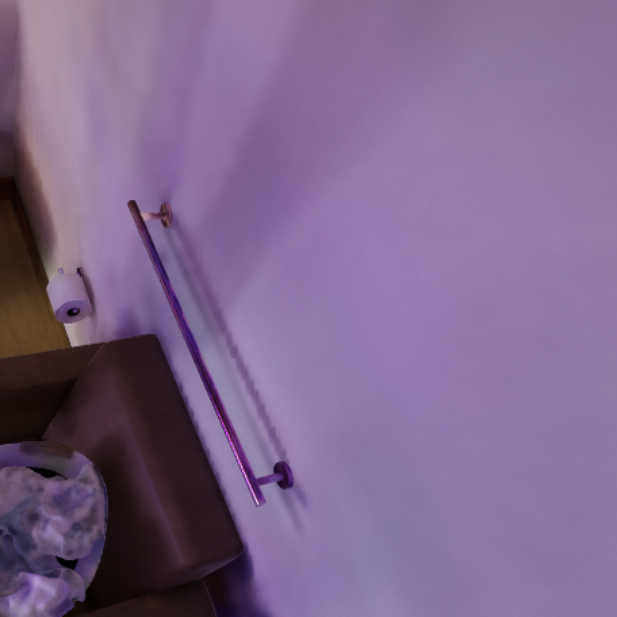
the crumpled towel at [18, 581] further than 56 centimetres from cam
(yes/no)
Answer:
Yes
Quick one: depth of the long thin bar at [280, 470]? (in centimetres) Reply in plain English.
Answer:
Seen from the camera, the long thin bar at [280, 470] lies at a depth of 106 centimetres.
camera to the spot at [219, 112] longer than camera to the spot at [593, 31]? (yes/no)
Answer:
Yes
